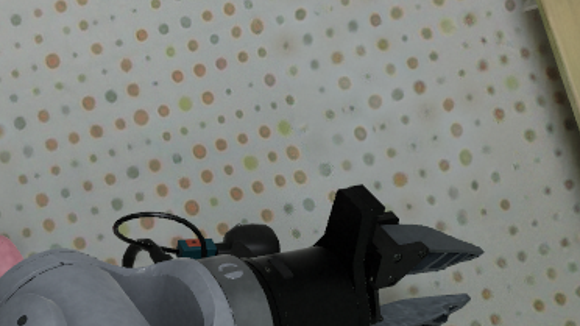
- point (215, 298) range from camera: 1049mm
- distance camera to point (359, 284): 1103mm
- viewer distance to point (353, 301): 1100mm
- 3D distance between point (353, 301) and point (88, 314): 160mm
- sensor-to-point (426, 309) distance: 1176mm
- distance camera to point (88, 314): 1016mm
